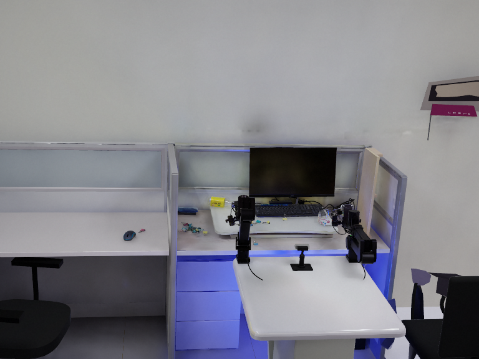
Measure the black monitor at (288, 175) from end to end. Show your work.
Physical size ≈ 54.4 cm
Edges: (249, 175), (335, 175)
Size in the image = 335 − 249 = 86 px
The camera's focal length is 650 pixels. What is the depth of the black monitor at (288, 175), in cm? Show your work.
Depth = focal length × physical size ÷ size in the image = 650 × 54.4 ÷ 86 = 411.2 cm
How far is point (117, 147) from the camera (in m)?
3.983
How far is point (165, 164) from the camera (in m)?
4.055
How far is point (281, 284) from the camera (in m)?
3.221
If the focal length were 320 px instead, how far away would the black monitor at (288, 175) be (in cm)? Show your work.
Depth = focal length × physical size ÷ size in the image = 320 × 54.4 ÷ 86 = 202.4 cm
